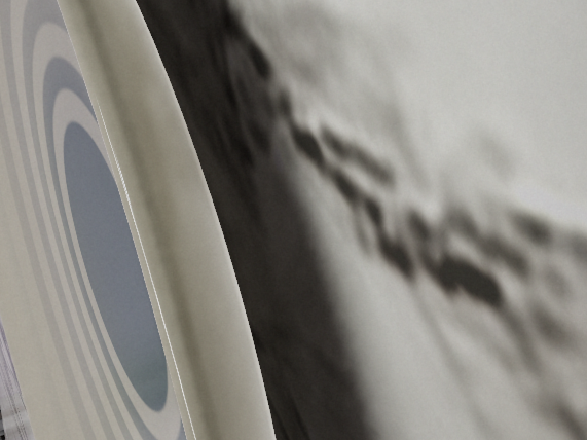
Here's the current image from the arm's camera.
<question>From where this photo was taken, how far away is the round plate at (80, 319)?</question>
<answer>The depth is 21.1 centimetres.</answer>
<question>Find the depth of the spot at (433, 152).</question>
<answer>About 7.9 centimetres.</answer>
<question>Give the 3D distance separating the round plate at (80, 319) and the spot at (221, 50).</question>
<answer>Roughly 11.6 centimetres.</answer>
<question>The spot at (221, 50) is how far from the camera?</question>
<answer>The camera is 11.4 centimetres from the spot at (221, 50).</answer>
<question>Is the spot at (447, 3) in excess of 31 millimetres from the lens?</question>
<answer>Yes</answer>
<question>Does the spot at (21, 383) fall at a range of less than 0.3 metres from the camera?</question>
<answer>Yes</answer>
